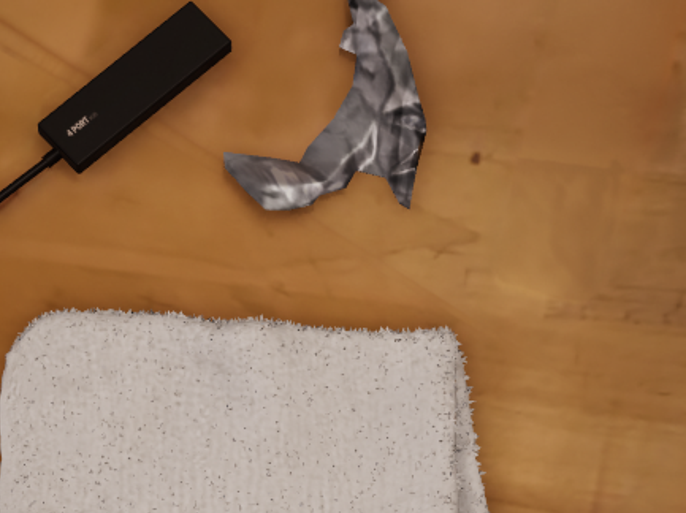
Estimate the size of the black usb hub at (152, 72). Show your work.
True size ≈ 9.3 cm
Edges: (57, 150), (213, 23)
Size in the image = √((213 − 57)² + (150 − 23)²) = 201 px
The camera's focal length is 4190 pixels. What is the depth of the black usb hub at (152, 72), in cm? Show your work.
Depth = focal length × true size ÷ size in the image = 4190 × 9.3 ÷ 201 = 193.9 cm
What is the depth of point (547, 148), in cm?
187.4
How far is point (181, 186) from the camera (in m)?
1.866
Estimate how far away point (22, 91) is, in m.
1.884
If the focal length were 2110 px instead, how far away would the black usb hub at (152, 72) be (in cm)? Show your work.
Depth = focal length × true size ÷ size in the image = 2110 × 9.3 ÷ 201 = 97.6 cm
